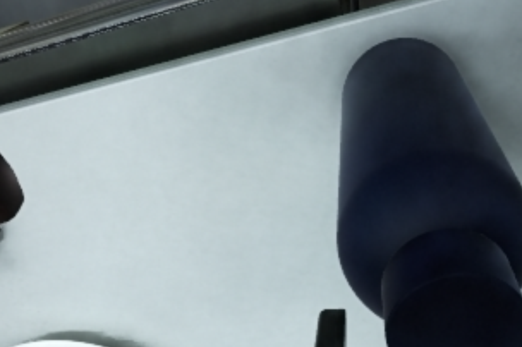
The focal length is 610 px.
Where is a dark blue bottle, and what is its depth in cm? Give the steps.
Pixel: (388, 109)
Edges: (338, 189), (504, 152)
Size in the image = √((504 - 338)² + (189 - 152)²) = 170 px
Real size ≈ 6.4 cm
Depth = focal length · real size / size in the image = 610 · 6.4 / 170 = 23.0 cm
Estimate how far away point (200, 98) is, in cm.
37.2
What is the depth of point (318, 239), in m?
0.421
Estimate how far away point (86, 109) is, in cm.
37.6
